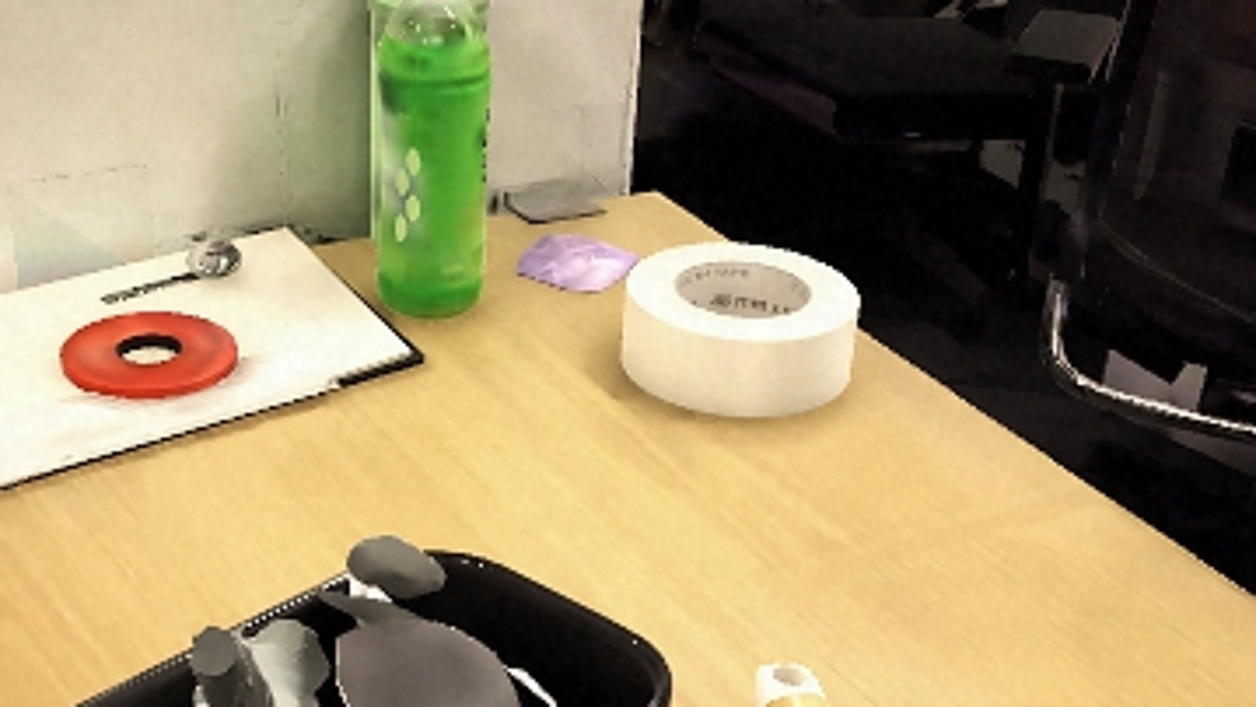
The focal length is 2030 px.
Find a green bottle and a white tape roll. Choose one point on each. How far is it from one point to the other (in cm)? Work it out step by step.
Green bottle: pixel (435, 159), depth ≈ 117.2 cm
White tape roll: pixel (715, 320), depth ≈ 113.4 cm
Gap across the image ≈ 18.7 cm
Depth gap = 117.2 - 113.4 = 3.8 cm
Total distance = sqrt(gap across the image^2 + depth gap^2) = sqrt(18.7^2 + 3.8^2) = 19.1 cm
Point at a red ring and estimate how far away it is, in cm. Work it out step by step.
Position in the image: (176, 376)
Edges: (59, 355), (237, 355)
Apparent span = 237 - 59 = 178 px
Actual span ≈ 9.8 cm
Depth = focal length * actual span / apparent span = 2030 * 9.8 / 178 = 111.8 cm
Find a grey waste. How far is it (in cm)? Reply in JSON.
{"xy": [397, 677], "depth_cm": 62.3}
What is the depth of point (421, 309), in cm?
122.2
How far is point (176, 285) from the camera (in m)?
1.235
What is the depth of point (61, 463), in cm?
104.6
